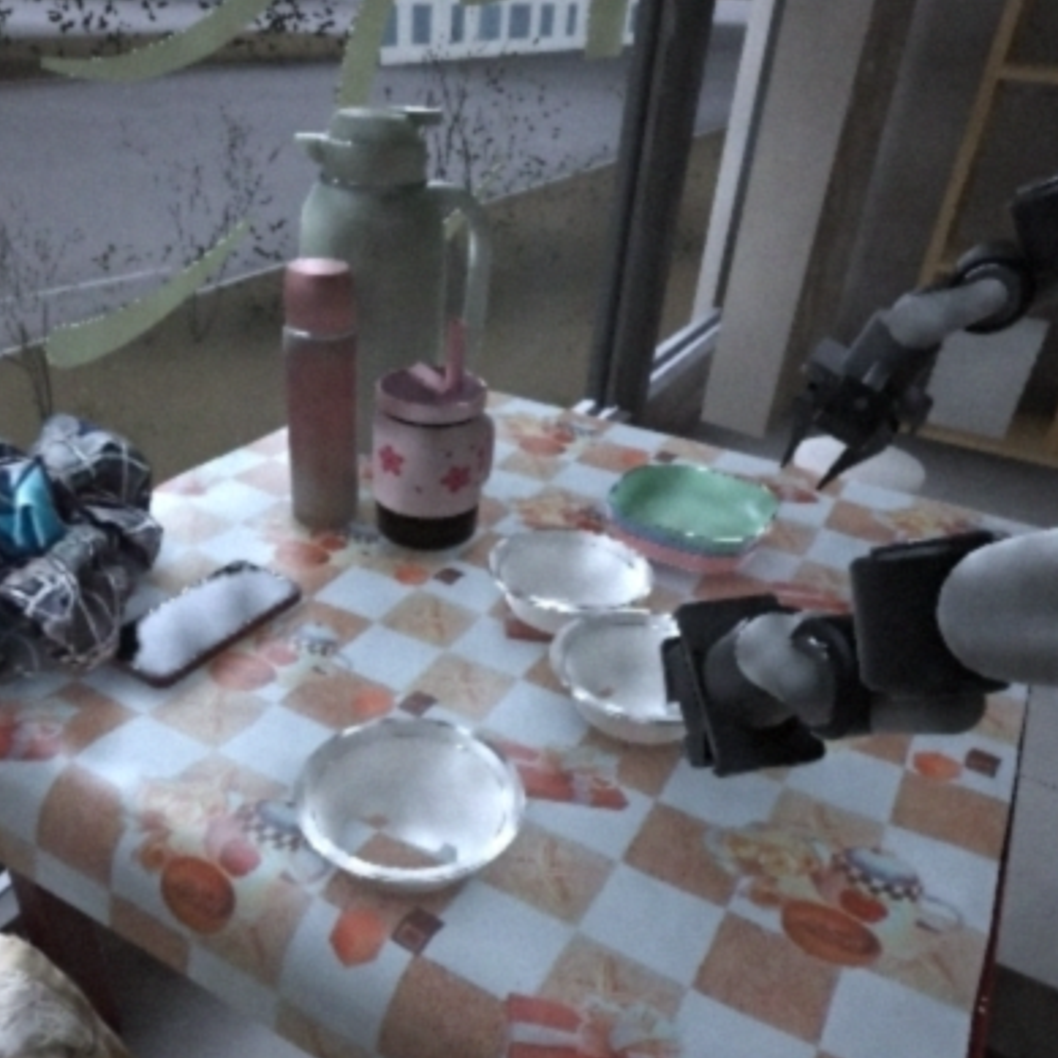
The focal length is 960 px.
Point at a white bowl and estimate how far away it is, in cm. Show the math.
Pixel: (463, 779)
Opposite edges: (294, 805), (524, 805)
Span in the image = 524 - 294 = 230 px
True span: about 13.3 cm
Depth = focal length * true span / span in the image = 960 * 13.3 / 230 = 55.5 cm
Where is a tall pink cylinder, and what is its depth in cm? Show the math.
Pixel: (335, 420)
Opposite edges: (320, 335), (320, 530)
Span in the image = 530 - 335 = 195 px
True span: about 18.4 cm
Depth = focal length * true span / span in the image = 960 * 18.4 / 195 = 90.6 cm
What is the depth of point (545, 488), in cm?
101.4
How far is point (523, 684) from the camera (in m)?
0.733
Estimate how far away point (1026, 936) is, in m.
1.239
